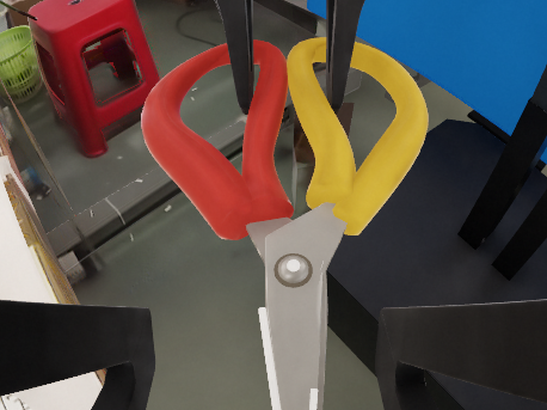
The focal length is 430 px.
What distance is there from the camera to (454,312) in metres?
0.051

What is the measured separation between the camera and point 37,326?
1.64 inches

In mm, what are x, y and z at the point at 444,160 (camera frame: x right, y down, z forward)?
(398, -105, 935)

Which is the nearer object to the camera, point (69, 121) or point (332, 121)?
point (332, 121)

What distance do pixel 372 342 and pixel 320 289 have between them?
0.730 meters

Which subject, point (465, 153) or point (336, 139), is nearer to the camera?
point (336, 139)

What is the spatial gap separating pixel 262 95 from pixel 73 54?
1.128 metres

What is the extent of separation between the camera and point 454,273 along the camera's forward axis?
75.7cm

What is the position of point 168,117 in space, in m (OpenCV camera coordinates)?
(-0.034, -0.029, 0.135)

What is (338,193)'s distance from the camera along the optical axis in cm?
11.5

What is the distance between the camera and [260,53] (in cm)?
16.5

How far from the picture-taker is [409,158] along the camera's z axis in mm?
126

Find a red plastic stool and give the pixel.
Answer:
(90,2)

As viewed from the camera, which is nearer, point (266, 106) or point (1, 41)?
point (266, 106)

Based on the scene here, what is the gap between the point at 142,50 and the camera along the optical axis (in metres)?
1.222

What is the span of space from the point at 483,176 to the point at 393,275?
0.362m

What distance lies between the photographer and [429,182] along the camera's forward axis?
0.895m

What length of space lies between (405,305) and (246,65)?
67.3cm
